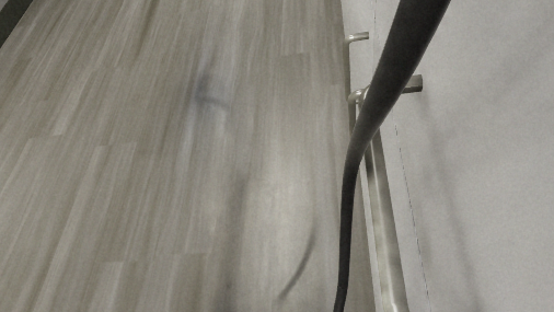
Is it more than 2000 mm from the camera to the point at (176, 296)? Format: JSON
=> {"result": false}
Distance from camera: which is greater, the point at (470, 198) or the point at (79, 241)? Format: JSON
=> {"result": "point at (79, 241)"}
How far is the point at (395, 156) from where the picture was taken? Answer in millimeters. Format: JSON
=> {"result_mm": 230}
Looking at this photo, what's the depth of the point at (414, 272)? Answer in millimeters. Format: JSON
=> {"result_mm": 194}
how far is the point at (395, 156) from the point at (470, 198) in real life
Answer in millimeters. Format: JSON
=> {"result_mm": 136}
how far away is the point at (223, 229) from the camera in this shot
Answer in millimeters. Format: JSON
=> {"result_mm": 930}
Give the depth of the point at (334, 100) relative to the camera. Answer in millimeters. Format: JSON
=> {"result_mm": 1096}
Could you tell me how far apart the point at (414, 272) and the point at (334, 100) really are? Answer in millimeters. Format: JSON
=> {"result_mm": 946}
